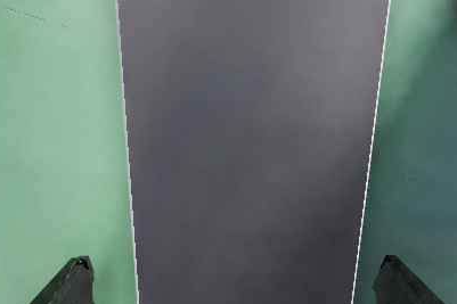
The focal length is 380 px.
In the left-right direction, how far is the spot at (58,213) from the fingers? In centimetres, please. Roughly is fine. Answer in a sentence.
The lateral move that lines the hand up with the spot at (58,213) is 6 cm left.
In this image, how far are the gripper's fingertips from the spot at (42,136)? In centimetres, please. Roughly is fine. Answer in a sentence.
Measured at the fingertips, my distance to the spot at (42,136) is 8 cm.
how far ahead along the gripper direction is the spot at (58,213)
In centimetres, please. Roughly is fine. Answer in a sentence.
In the gripper's forward direction, the gap from the tips to the spot at (58,213) measures 2 cm.
